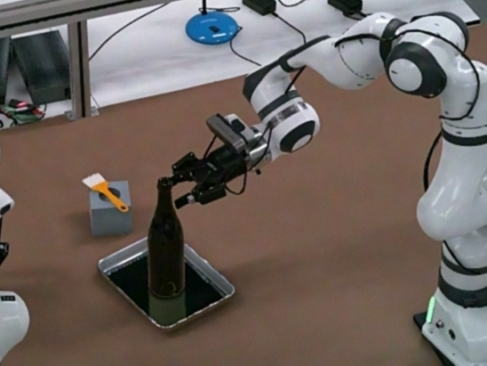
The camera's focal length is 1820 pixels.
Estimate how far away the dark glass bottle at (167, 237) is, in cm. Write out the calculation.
Real size ≈ 7.8 cm
Endpoints: (147, 237), (183, 237)
Size in the image = 183 - 147 = 36 px
Distance = focal length × real size / size in the image = 1820 × 7.8 / 36 = 394.3 cm
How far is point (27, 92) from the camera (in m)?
4.552
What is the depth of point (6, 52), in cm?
460.5
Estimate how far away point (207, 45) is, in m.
4.694
